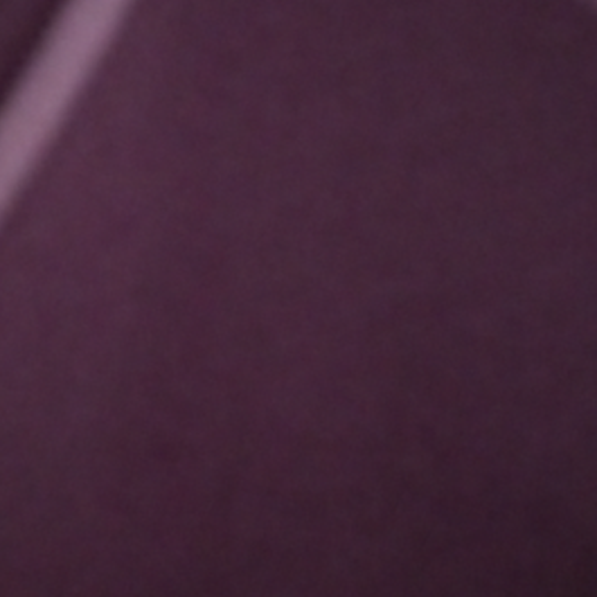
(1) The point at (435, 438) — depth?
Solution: 8.4 cm
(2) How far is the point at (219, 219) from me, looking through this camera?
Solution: 8.1 cm
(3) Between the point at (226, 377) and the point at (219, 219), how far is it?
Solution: 0.9 cm
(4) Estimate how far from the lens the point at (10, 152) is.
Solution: 8.2 cm
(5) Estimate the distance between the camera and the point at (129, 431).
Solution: 8.3 cm
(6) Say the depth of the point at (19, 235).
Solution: 8.2 cm
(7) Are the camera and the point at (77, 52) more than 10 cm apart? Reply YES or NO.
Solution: NO
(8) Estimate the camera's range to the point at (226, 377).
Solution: 8.2 cm
